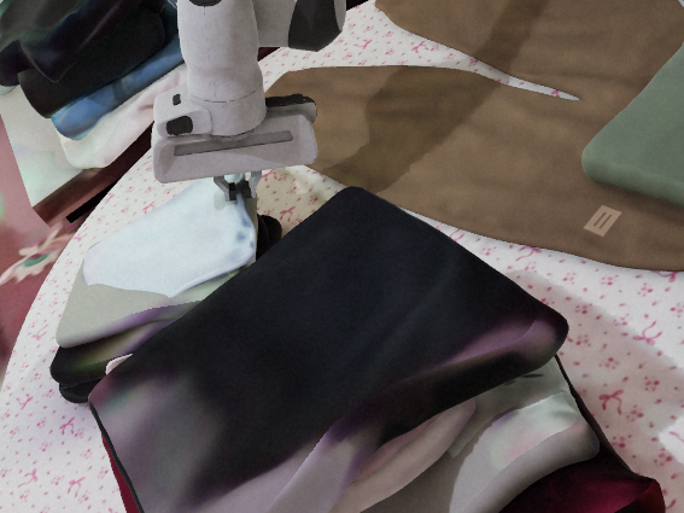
Q1. Tell me the distance between the folded light blue shirt seen at (198, 255) and the folded black sweater seen at (200, 413).
A1. Around 1.5 feet.

Q2. Checking: how far is the folded light blue shirt seen at (198, 255) from my camera right now?
A2. Around 4.3 feet.

Q3. Range to the folded black sweater seen at (200, 413)?
A3. Around 2.9 feet.

